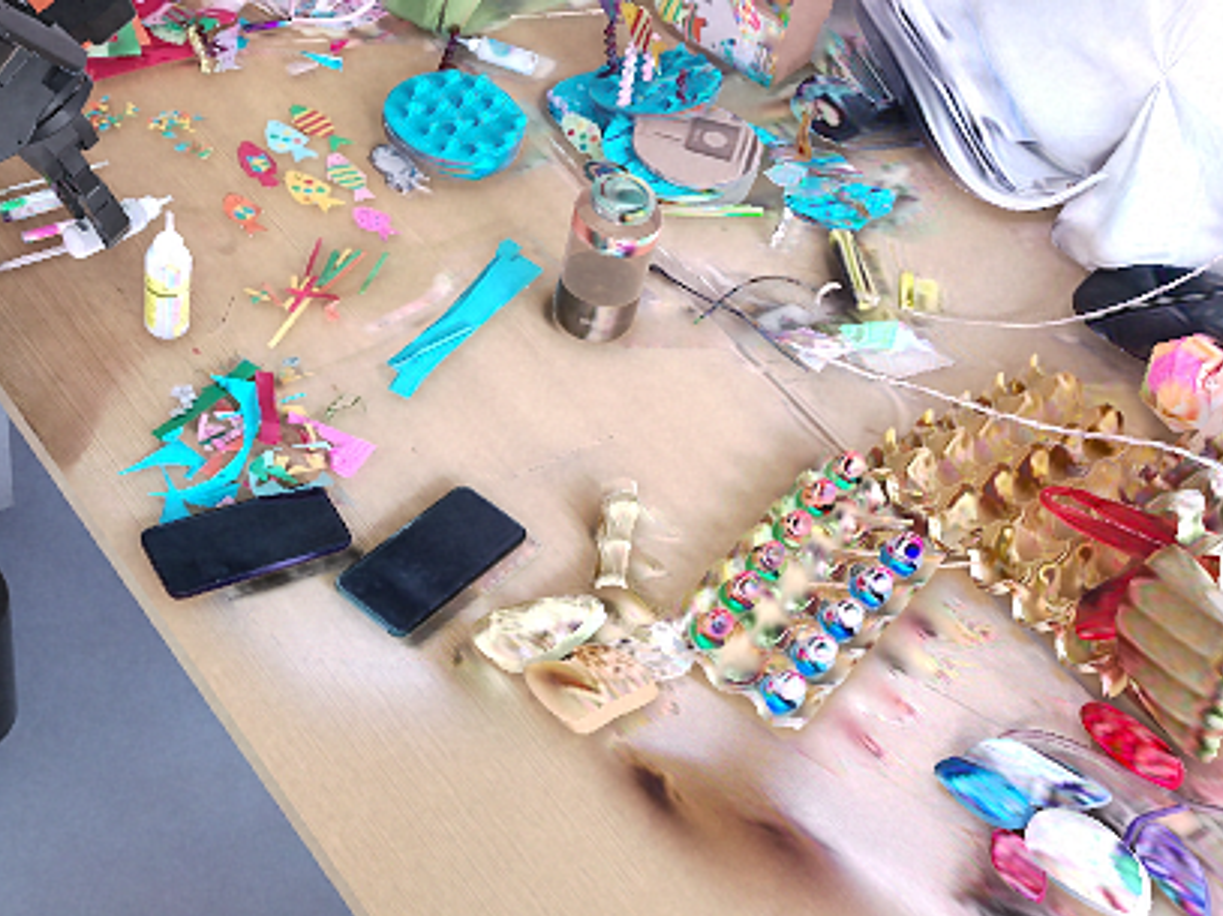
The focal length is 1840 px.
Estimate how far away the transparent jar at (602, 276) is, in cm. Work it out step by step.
Actual size ~ 16.3 cm
Opposite edges: (586, 342), (629, 171)
Size in the image = sqrt((629 - 586)**2 + (342 - 171)**2) = 176 px
Distance = focal length * actual size / size in the image = 1840 * 16.3 / 176 = 170.4 cm
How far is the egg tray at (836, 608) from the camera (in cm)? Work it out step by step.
Actual size ~ 14.5 cm
Opposite edges: (747, 531), (866, 651)
Size in the image = sqrt((866 - 747)**2 + (651 - 531)**2) = 169 px
Distance = focal length * actual size / size in the image = 1840 * 14.5 / 169 = 157.9 cm
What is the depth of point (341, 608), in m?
1.50
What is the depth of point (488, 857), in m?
1.37
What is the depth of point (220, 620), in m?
1.47
